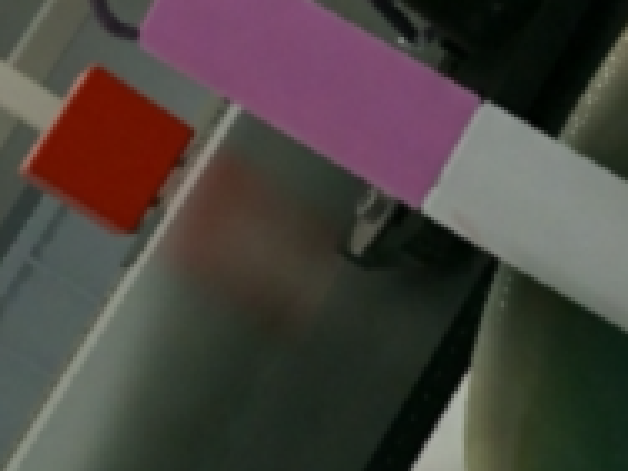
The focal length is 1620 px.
Which of the pink pen cap at pixel (258,71) and pixel (168,238) is the camera farther from?
pixel (168,238)

How far off is pixel (218,48) from whoever took this picture?
149 millimeters

I want the one farther from the camera, pixel (445,349) or pixel (151,265).
pixel (151,265)

quick q: pixel (496,305) farther from cam than pixel (536,31)? Write 1 for yes and 0 for no.
0

how far between the pink pen cap at pixel (258,71) and pixel (536,31)
306 millimeters

What distance separates pixel (222,422) from the camera?
571 millimeters

